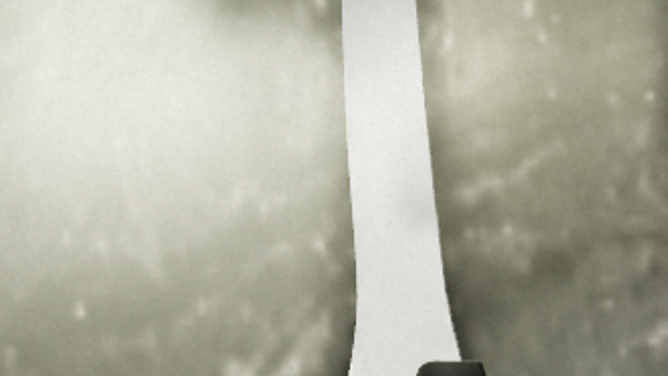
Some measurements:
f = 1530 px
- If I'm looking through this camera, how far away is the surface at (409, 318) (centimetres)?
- It's about 21.0 centimetres away.
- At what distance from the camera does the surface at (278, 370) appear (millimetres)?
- The depth is 218 millimetres.
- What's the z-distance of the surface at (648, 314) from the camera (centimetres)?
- I'd say 22.1 centimetres.
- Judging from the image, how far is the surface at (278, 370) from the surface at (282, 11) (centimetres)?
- Roughly 5.1 centimetres.
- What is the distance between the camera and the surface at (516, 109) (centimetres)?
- Around 21.5 centimetres.
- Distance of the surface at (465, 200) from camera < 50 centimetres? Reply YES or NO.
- YES
